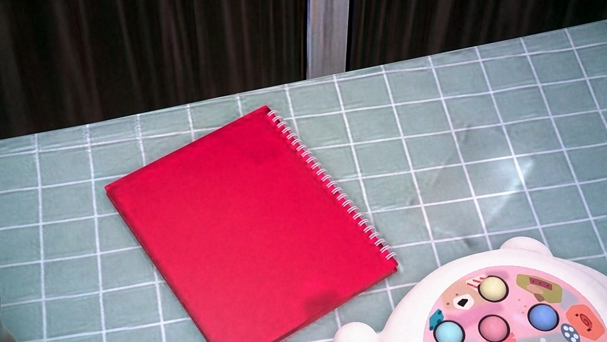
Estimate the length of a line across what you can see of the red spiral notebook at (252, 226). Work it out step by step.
Real span ≈ 17.5 cm
Edge pixels: (168, 285), (329, 174)
Span in pixels = √((329 − 168)² + (285 − 174)²) = 196 px
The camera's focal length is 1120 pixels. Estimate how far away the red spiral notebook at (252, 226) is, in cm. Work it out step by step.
Distance = focal length × real span / span in pixels = 1120 × 17.5 / 196 = 100.0 cm
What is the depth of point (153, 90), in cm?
152.4
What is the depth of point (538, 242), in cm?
93.5
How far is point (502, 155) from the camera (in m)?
1.020
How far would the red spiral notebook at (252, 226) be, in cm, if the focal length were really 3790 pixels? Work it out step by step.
Distance = focal length × real span / span in pixels = 3790 × 17.5 / 196 = 338.4 cm
